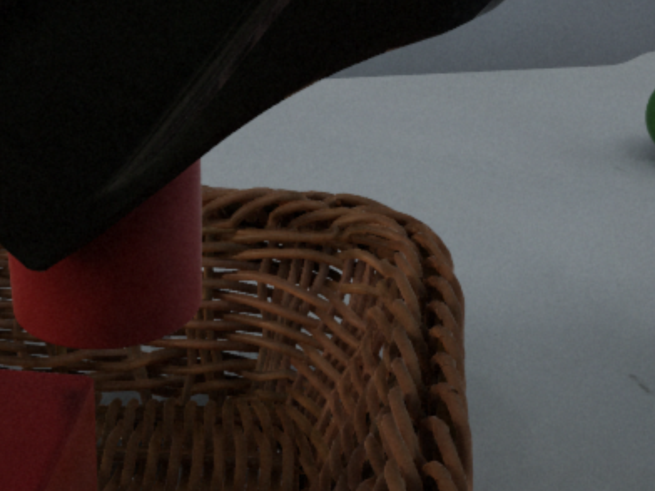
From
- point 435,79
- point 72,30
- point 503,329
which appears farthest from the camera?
point 435,79

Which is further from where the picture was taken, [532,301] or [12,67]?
[532,301]

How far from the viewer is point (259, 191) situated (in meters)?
0.29

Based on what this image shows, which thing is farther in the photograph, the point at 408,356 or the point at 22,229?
the point at 408,356

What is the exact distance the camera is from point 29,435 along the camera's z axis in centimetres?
18.1

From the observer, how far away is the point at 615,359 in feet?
1.17

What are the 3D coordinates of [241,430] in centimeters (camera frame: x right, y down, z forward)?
(-2.2, 4.8, 28.4)

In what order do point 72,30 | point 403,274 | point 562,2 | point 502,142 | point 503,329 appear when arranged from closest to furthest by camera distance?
1. point 72,30
2. point 403,274
3. point 503,329
4. point 502,142
5. point 562,2

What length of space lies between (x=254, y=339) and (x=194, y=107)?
0.570 ft

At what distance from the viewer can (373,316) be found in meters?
0.26

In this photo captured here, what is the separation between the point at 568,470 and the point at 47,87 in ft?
0.70

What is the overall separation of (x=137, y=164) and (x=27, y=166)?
0.01 meters

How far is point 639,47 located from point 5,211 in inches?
26.33

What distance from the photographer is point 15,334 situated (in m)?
0.29

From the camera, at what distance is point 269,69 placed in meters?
0.11

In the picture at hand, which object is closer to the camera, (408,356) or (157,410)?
(408,356)

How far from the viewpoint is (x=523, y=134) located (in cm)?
56.7

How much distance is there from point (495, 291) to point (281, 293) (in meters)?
0.13

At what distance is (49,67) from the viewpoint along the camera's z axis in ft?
0.42

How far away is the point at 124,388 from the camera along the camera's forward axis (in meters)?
0.29

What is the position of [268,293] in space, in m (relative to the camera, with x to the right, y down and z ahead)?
(-0.016, 0.013, 0.295)

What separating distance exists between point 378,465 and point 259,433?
0.08 metres

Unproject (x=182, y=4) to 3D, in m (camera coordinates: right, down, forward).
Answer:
(-0.016, -0.027, 0.120)
